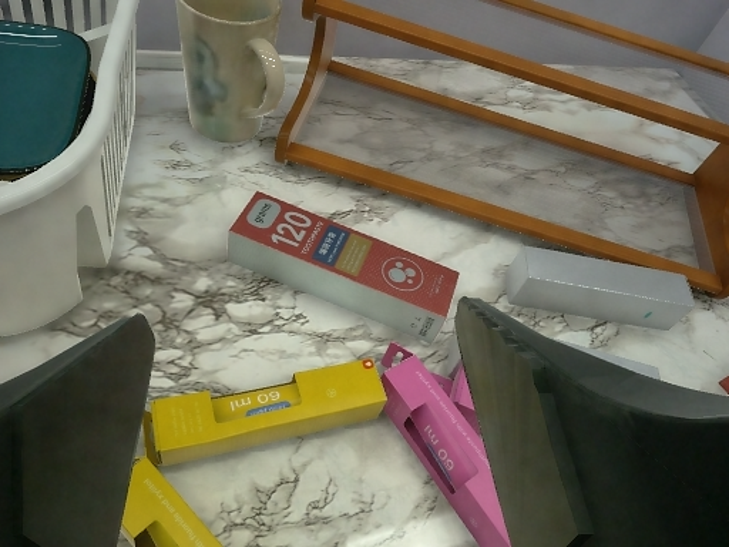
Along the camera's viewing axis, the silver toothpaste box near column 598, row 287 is 51.7 cm out.
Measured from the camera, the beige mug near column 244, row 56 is 50.9 cm away.
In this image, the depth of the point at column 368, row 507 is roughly 39.7 cm.
